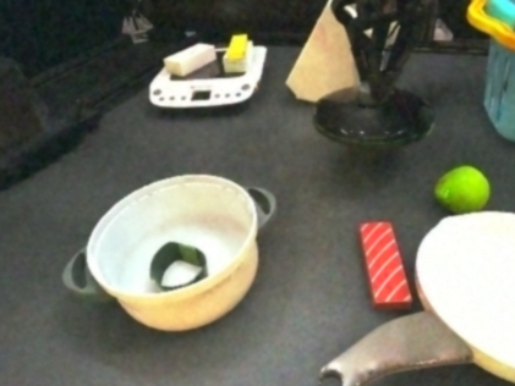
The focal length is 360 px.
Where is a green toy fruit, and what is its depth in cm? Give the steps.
Pixel: (459, 192)
Edges: (446, 174), (481, 208)
Size in the image = sqrt((481 - 446)^2 + (208 - 174)^2) = 49 px
Real size: about 3.8 cm
Depth = focal length * real size / size in the image = 360 * 3.8 / 49 = 27.9 cm
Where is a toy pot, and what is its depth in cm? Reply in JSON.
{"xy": [218, 219], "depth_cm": 32.0}
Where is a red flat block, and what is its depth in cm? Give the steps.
Pixel: (384, 288)
Edges: (365, 269), (400, 263)
Size in the image = sqrt((400 - 365)^2 + (269 - 263)^2) = 36 px
Real size: about 2.7 cm
Depth = focal length * real size / size in the image = 360 * 2.7 / 36 = 27.0 cm
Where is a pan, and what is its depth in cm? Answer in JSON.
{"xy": [508, 308], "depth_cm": 24.1}
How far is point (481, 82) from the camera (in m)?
0.50
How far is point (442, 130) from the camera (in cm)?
41.6
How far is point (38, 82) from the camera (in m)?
0.62
